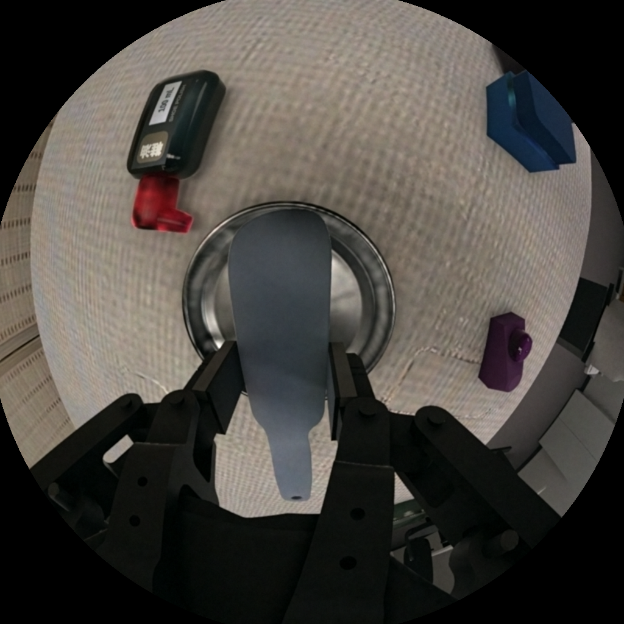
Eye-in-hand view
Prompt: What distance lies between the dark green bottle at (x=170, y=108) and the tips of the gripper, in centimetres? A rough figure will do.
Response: approx 16 centimetres

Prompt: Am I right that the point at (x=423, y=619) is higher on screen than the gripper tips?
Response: No.

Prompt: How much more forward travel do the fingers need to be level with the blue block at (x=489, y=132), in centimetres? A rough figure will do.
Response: 6 centimetres more.

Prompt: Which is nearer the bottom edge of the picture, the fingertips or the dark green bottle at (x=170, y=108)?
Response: The fingertips are nearer the bottom of the picture than the dark green bottle at (x=170, y=108).

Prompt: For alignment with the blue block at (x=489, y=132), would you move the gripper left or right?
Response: The answer is right.

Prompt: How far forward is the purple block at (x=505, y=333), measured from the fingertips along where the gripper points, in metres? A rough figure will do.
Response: 0.04 metres.

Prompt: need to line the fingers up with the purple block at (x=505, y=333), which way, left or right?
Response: Confirmed: right.

